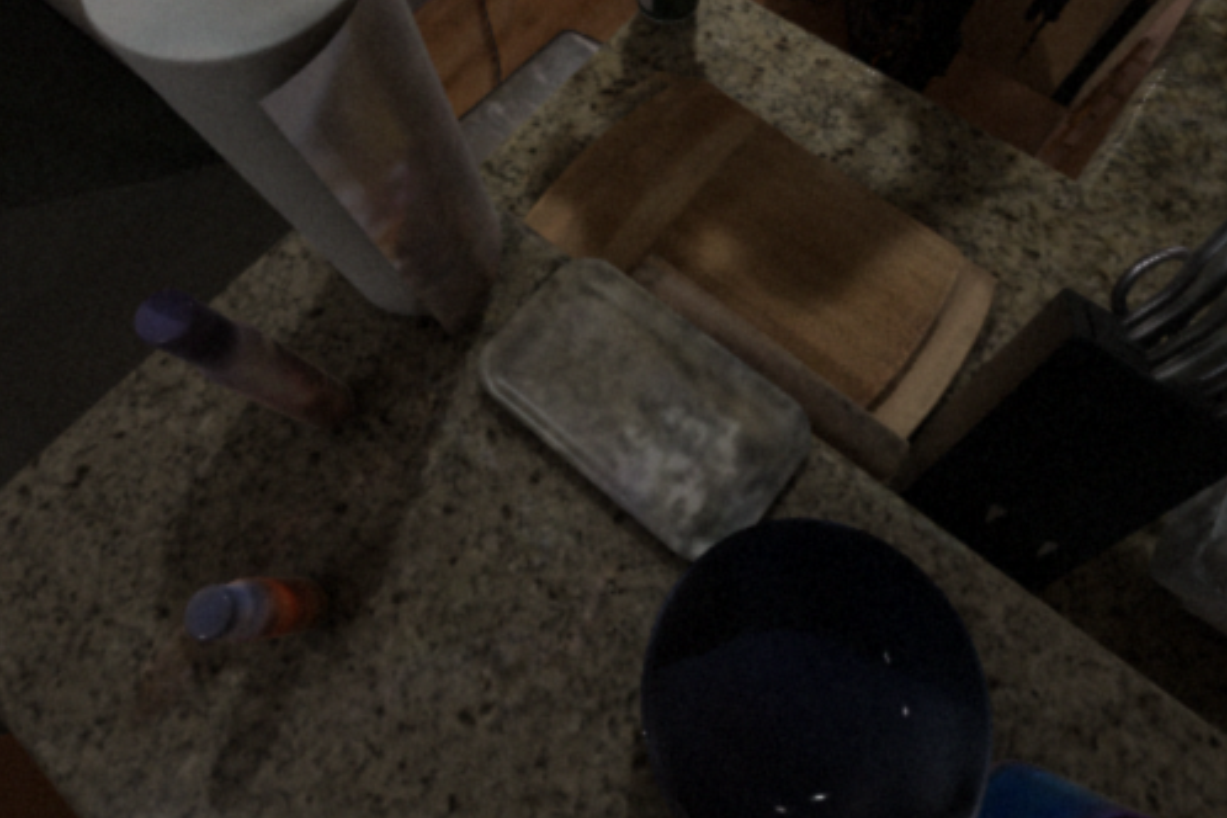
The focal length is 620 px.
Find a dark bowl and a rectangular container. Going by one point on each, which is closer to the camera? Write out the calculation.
Dark bowl: pixel (824, 735), depth ≈ 42.0 cm
Rectangular container: pixel (629, 358), depth ≈ 51.5 cm
Comparison: 42.0 < 51.5
Closer: dark bowl
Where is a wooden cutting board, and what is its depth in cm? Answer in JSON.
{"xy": [976, 301], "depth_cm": 64.1}
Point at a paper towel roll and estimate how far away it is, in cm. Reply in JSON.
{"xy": [331, 87], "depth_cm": 28.8}
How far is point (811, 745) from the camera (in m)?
0.418
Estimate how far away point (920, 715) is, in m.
0.408
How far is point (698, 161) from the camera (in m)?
0.680
